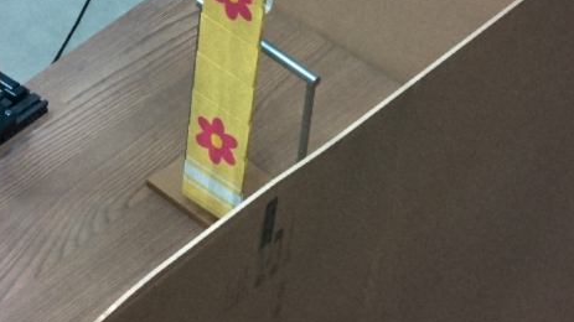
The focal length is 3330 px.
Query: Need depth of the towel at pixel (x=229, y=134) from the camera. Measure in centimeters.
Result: about 426 cm
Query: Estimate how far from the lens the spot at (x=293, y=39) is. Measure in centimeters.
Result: about 470 cm
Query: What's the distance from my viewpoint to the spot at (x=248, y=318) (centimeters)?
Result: about 349 cm
